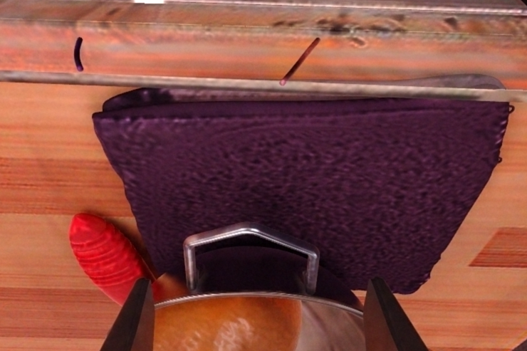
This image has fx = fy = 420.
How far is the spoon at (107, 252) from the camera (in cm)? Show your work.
Real size ≈ 2.3 cm
Edge pixels: (84, 271), (127, 238)
Size in the image = √((127 − 84)² + (271 − 238)²) = 54 px
Distance from the camera = focal length × real size ÷ size in the image = 420 × 2.3 ÷ 54 = 17.9 cm
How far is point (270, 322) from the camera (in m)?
0.136
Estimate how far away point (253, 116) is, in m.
0.104
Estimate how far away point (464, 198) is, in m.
0.134
